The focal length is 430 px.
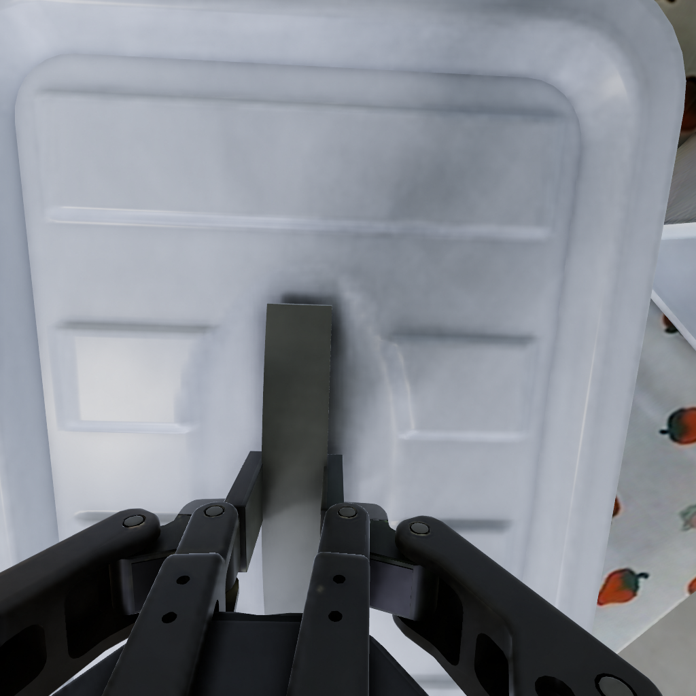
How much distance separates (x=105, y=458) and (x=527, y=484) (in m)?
0.16

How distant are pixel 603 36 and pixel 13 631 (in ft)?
0.68

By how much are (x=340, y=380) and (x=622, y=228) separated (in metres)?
0.11

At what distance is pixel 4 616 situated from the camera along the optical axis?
80 mm

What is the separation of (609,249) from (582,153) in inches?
1.33

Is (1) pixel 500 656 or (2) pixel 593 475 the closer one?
(1) pixel 500 656

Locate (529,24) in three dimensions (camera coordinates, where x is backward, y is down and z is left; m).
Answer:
(-0.129, -0.096, -0.054)

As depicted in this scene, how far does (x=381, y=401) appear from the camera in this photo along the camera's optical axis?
0.16 metres

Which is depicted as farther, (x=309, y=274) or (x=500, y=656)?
(x=309, y=274)

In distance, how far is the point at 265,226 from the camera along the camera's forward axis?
148mm

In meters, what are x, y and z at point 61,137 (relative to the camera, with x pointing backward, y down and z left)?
(-0.139, -0.067, 0.092)

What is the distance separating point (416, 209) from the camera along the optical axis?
0.15 meters

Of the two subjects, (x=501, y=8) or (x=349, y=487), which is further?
(x=349, y=487)

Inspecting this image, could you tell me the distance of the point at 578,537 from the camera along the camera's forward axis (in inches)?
6.49

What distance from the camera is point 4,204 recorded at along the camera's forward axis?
14.1cm

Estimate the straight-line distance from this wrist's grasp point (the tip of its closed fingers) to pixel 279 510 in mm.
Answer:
14

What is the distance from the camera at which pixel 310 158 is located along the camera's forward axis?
0.14 m

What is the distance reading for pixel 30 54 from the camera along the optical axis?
0.441 feet

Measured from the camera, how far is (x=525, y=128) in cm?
14.2

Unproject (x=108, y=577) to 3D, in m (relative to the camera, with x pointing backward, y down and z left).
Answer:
(-0.110, 0.058, 0.061)

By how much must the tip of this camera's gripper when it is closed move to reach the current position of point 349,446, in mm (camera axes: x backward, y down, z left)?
(-10, -10, -19)

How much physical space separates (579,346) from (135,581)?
0.499 feet

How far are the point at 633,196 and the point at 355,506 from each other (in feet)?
0.43

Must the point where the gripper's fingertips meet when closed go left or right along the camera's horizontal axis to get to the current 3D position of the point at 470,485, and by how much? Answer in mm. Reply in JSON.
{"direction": "right", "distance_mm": 67}

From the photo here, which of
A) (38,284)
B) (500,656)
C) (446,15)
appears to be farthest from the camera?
(38,284)

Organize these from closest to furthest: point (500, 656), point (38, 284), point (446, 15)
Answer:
point (500, 656)
point (446, 15)
point (38, 284)

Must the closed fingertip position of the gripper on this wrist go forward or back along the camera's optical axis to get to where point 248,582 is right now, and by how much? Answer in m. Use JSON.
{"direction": "forward", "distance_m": 0.019}
